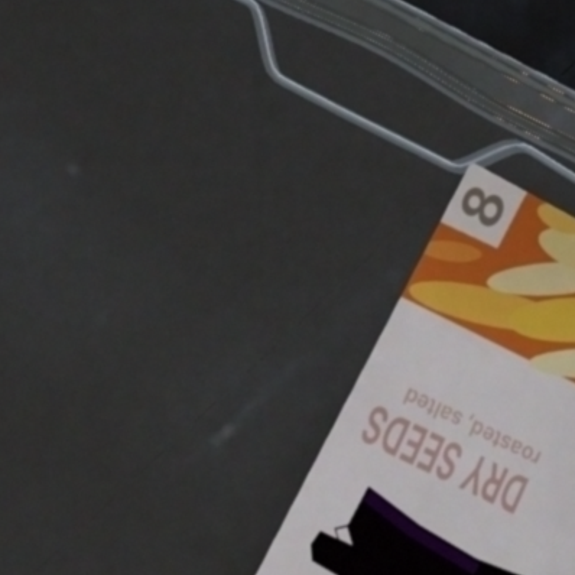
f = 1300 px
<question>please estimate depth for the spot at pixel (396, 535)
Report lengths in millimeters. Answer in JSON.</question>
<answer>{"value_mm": 209}</answer>
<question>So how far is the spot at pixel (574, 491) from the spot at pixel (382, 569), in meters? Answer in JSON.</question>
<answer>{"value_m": 0.03}</answer>
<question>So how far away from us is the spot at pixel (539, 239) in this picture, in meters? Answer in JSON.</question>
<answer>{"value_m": 0.22}</answer>
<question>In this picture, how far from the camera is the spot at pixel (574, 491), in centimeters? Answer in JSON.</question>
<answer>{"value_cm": 21}</answer>
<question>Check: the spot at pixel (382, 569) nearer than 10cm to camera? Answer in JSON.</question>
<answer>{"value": false}</answer>
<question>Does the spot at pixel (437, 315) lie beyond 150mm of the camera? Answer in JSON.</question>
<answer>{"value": true}</answer>
